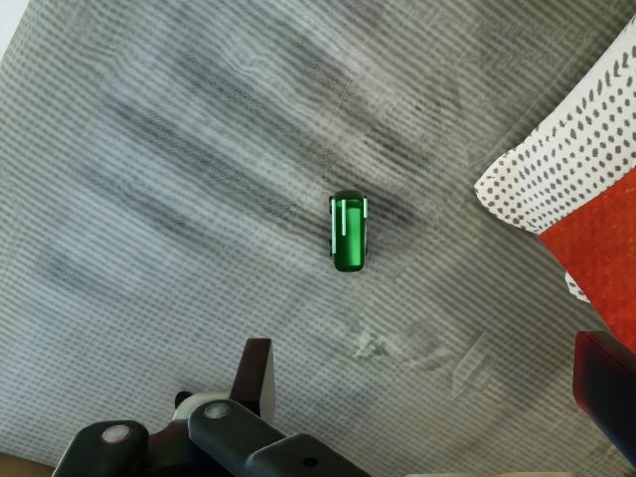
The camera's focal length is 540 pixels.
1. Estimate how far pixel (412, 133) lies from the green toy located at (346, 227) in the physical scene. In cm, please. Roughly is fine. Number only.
8
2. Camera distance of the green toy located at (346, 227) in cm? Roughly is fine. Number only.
38
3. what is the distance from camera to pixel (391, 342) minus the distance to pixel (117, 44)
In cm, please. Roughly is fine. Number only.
9
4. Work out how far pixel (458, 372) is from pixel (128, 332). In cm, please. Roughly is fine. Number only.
28
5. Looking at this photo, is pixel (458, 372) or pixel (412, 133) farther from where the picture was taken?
pixel (458, 372)
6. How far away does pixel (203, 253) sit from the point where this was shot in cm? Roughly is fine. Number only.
41
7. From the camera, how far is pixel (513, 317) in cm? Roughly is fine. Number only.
43
